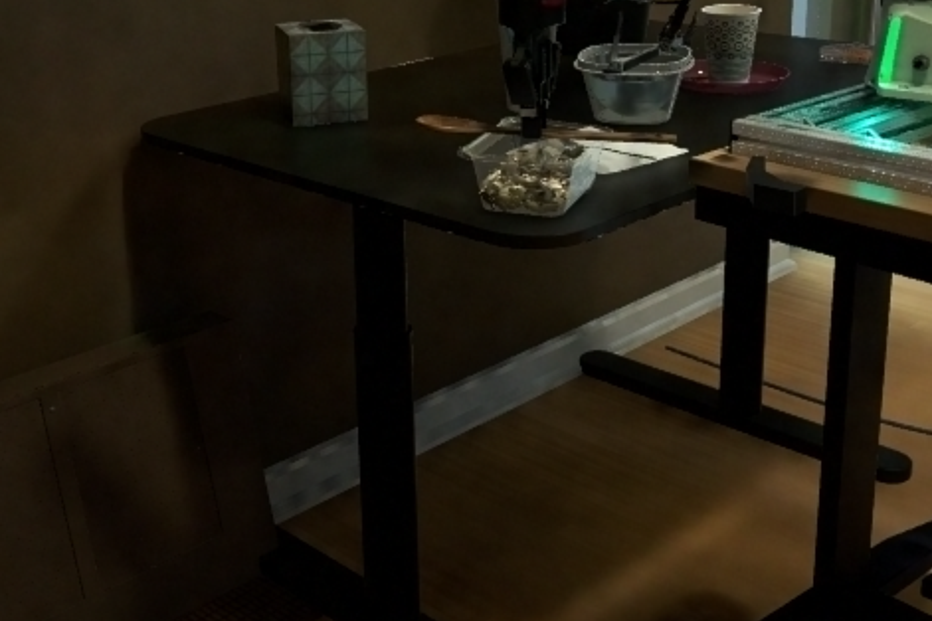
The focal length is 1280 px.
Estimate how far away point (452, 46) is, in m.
2.332
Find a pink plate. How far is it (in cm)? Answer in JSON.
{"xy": [774, 76], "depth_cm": 201.1}
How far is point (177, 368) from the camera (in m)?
1.950
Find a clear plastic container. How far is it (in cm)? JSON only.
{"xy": [576, 171], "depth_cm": 139.5}
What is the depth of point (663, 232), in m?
2.910
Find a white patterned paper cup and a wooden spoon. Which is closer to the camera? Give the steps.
White patterned paper cup: at (719, 34), depth ≈ 193.2 cm
Wooden spoon: at (626, 137), depth ≈ 139.0 cm
Compare the depths: 139.0 < 193.2
Closer: wooden spoon
